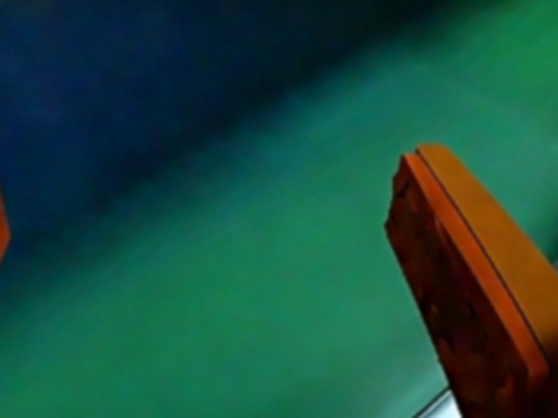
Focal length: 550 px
<question>what depth is pixel (357, 241) at</question>
<answer>208 millimeters</answer>
<question>How much distance separates the camera from pixel (71, 239)?</question>
<answer>192 millimeters</answer>
<question>i need the depth for pixel (190, 284)</question>
<answer>193 millimeters</answer>
<question>Could you work out the distance between pixel (125, 261) and pixel (357, 241)?</question>
<answer>87 millimeters</answer>
